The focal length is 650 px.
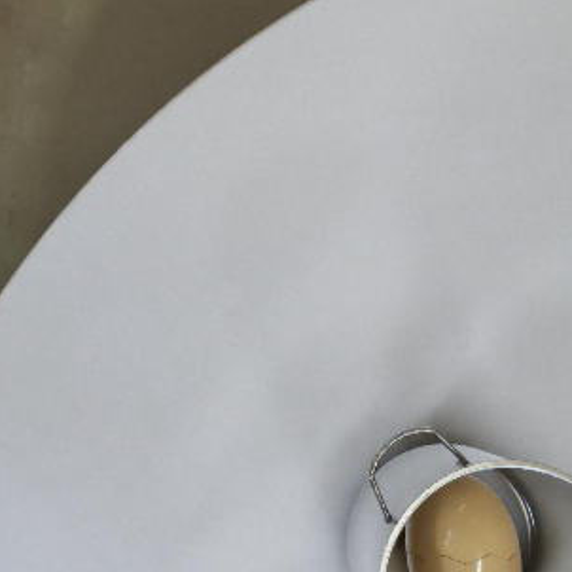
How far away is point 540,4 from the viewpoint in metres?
0.335

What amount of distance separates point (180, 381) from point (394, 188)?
135 millimetres

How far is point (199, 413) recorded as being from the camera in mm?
293

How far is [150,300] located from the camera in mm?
297

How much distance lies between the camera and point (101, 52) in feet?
3.477

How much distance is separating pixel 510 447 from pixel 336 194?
14.3 cm

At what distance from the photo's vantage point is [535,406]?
312 mm

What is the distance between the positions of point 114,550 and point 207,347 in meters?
0.101

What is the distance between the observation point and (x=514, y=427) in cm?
31.0

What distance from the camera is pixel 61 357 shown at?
0.289 m

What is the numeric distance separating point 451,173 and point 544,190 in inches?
1.76

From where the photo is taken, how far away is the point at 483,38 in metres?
0.330

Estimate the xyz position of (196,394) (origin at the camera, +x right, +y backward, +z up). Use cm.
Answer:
(-4.2, -29.4, -5.1)

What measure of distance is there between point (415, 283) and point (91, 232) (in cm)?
15.3

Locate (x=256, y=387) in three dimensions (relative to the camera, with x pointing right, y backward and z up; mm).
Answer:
(-15, -298, -48)

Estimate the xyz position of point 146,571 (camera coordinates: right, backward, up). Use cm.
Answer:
(-6.4, -28.2, -13.0)

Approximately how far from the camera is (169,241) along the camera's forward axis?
0.987 ft
